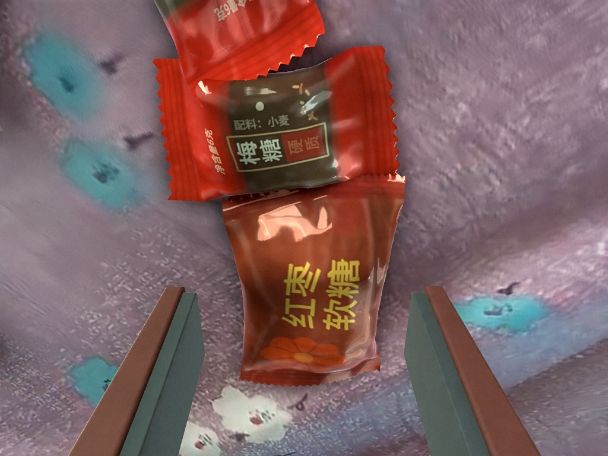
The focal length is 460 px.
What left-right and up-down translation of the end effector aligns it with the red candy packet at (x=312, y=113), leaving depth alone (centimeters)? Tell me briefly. Just 0.2 cm right and 4.4 cm up.
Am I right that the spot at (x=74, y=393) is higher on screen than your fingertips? No.
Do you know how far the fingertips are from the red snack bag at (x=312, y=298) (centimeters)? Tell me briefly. Estimated at 1.0 cm.
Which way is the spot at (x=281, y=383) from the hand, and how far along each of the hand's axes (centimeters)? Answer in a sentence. It needs 0.8 cm left, 4.4 cm down and 2.0 cm forward.
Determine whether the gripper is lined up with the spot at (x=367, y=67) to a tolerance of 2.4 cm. No.
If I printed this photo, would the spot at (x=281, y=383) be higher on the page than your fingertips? No.
